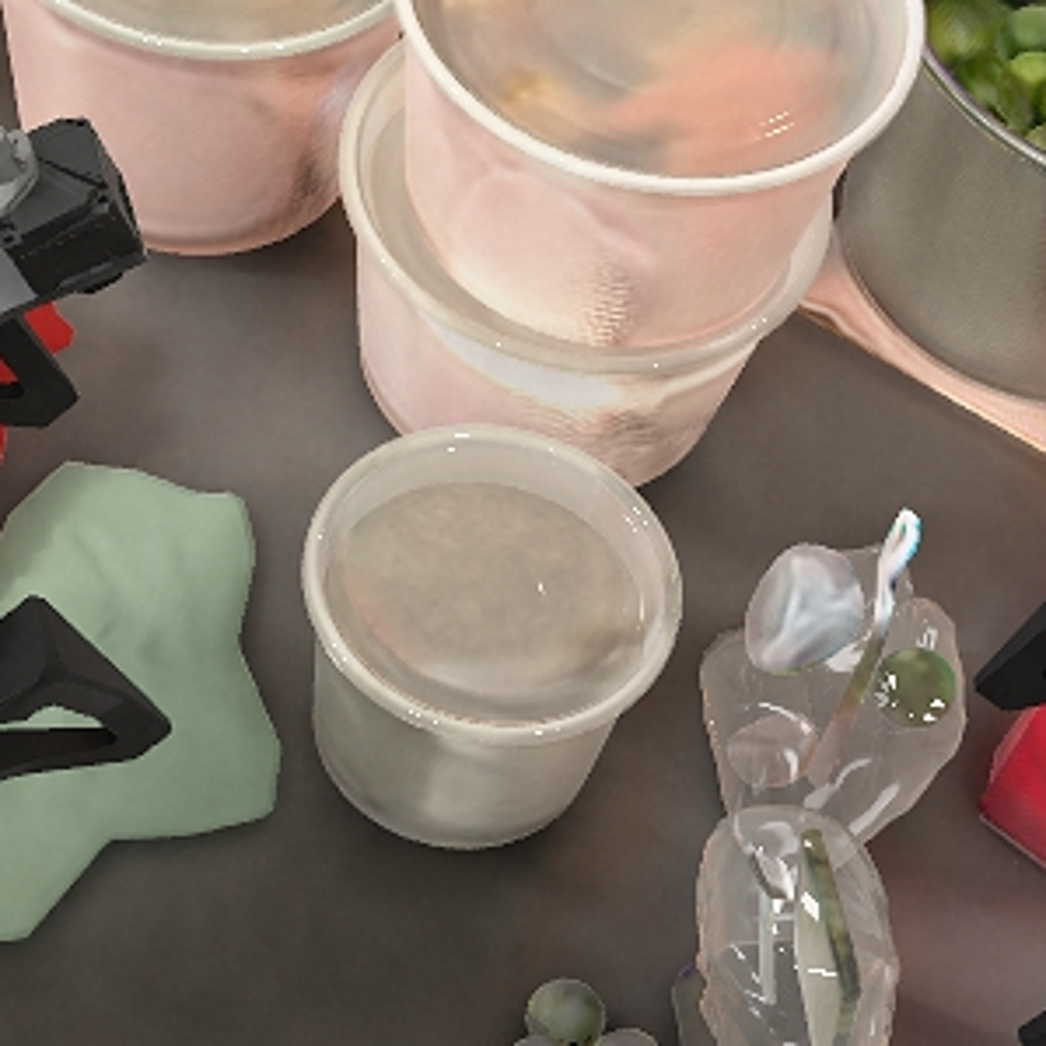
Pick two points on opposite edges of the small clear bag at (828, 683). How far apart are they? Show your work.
True span ≈ 8.1 cm
Edge pixels: (787, 549), (875, 832)
Span in the image = √((875 − 787)² + (832 − 549)²) = 296 px
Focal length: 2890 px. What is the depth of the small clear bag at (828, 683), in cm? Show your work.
Distance from the camera = focal length × true span ÷ span in the image = 2890 × 8.1 ÷ 296 = 79.1 cm
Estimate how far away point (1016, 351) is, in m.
0.875
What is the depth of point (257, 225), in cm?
88.9
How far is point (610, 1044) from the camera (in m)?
0.743
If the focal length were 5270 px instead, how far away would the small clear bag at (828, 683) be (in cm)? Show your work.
Distance from the camera = focal length × true span ÷ span in the image = 5270 × 8.1 ÷ 296 = 144.2 cm
